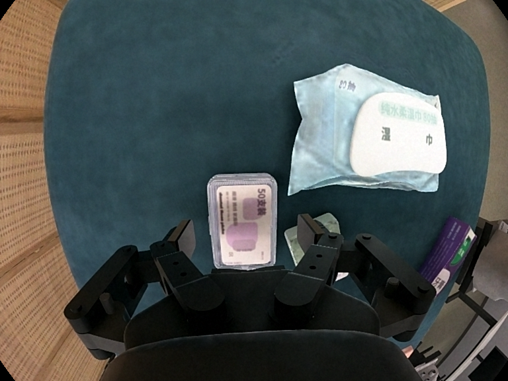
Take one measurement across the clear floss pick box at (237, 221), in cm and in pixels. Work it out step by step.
Physical size ~ 5.7 cm
Endpoints: (208, 221), (276, 221)
Size in the image = 276 - 208 = 68 px
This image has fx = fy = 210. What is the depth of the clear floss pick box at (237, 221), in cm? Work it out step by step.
Depth = focal length * physical size / size in the image = 210 * 5.7 / 68 = 17.6 cm
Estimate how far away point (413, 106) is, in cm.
13.0
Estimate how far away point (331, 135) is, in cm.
14.4
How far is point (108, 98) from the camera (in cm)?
16.1
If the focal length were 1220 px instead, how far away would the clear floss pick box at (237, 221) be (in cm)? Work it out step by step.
Depth = focal length * physical size / size in the image = 1220 * 5.7 / 68 = 102.3 cm
